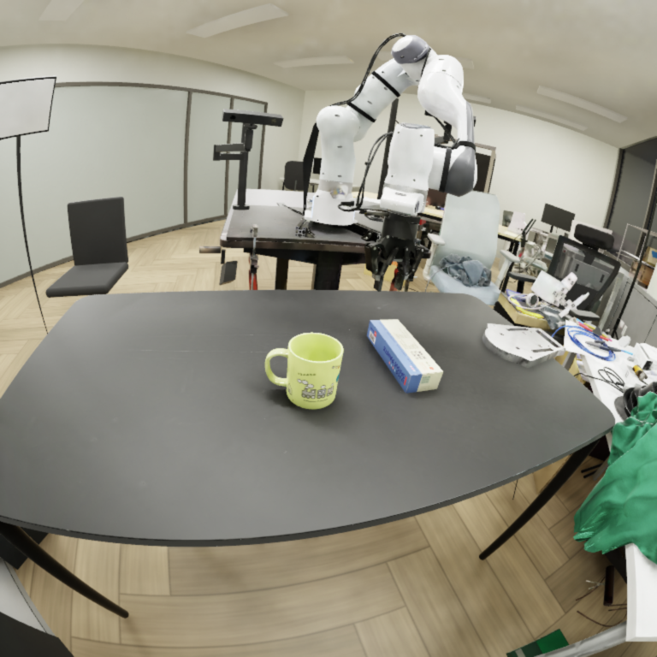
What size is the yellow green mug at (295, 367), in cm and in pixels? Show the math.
Real span ≈ 11.8 cm
Opposite edges: (265, 362), (338, 375)
Apparent span = √((338 - 265)² + (375 - 362)²) = 74 px
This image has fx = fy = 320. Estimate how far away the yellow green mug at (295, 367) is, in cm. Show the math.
Depth = focal length · real span / apparent span = 320 · 11.8 / 74 = 51.0 cm
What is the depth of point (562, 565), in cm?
82.1
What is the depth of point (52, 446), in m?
0.339
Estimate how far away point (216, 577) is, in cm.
79.2
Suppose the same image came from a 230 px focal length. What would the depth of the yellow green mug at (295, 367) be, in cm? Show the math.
Depth = focal length · real span / apparent span = 230 · 11.8 / 74 = 36.7 cm
